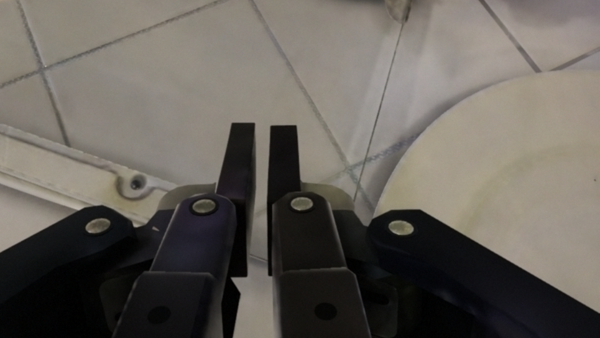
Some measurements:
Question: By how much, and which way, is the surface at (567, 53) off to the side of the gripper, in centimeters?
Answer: right 15.2

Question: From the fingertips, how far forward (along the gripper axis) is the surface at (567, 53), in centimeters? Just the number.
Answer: 12.2

